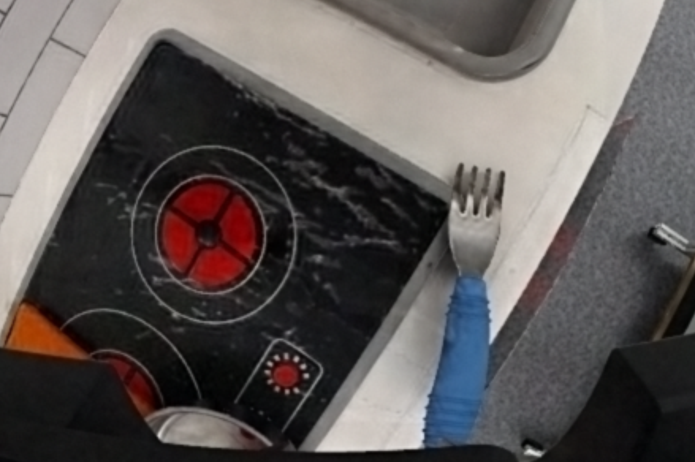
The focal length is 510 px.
The gap between the jaw tips and the blue handled fork at (455, 394) is about 6.7 cm.
The along-axis distance from the fingertips to pixel (366, 317) works out to 9.8 cm.
